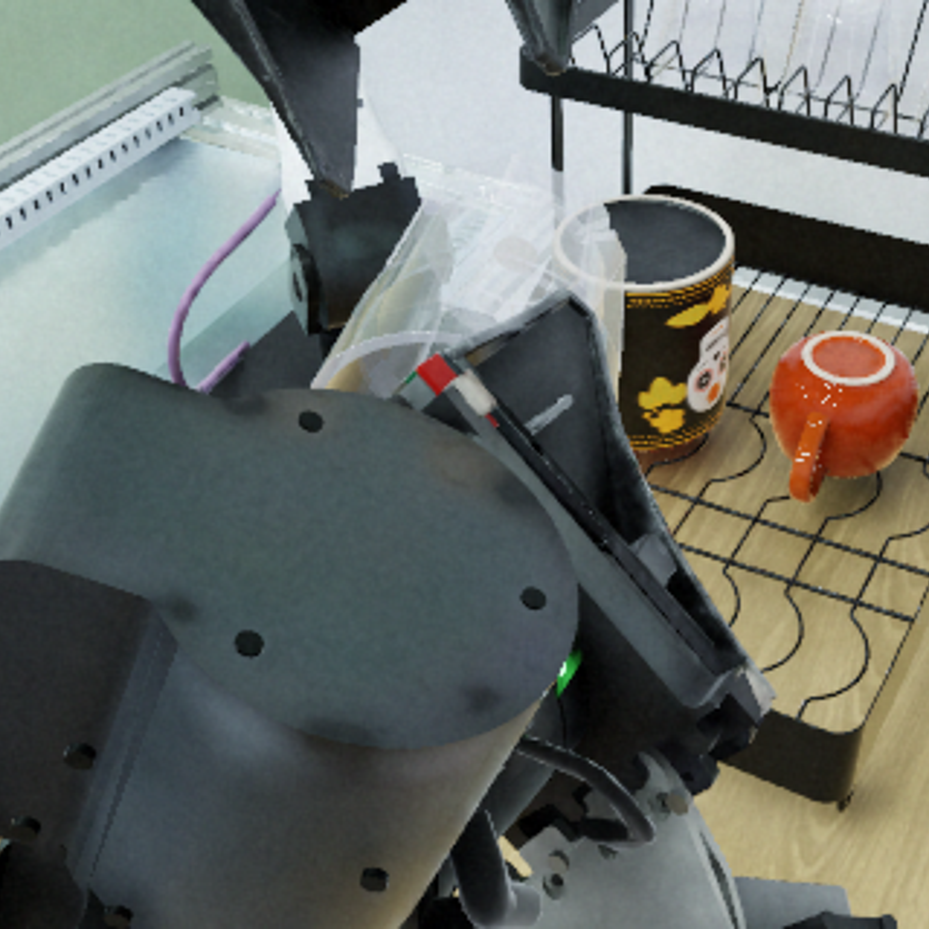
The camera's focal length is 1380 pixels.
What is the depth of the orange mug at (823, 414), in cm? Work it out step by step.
Actual size ~ 8.3 cm
Edge pixels: (772, 428), (917, 389)
Size in the image = sqrt((917 - 772)**2 + (428 - 389)**2) = 150 px
Depth = focal length * actual size / size in the image = 1380 * 8.3 / 150 = 76.4 cm
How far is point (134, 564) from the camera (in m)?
0.151
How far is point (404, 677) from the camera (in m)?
0.153
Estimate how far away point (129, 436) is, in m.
0.164
